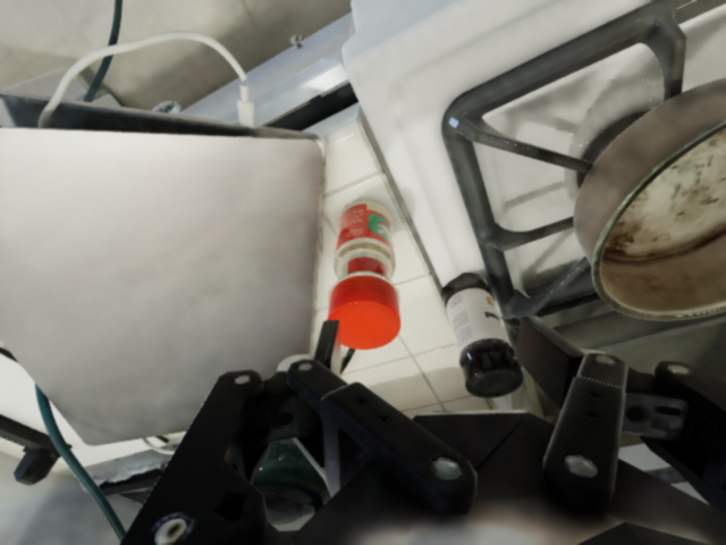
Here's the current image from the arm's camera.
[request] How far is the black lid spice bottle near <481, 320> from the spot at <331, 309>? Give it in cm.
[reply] Around 14.9 centimetres
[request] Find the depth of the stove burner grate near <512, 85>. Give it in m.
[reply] Around 0.227 metres
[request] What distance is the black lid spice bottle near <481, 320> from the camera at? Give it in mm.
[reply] Around 297 millimetres
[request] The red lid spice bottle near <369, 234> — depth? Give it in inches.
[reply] Around 9.7 inches
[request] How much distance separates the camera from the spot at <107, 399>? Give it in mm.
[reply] Around 355 millimetres
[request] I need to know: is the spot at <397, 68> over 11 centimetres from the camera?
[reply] Yes
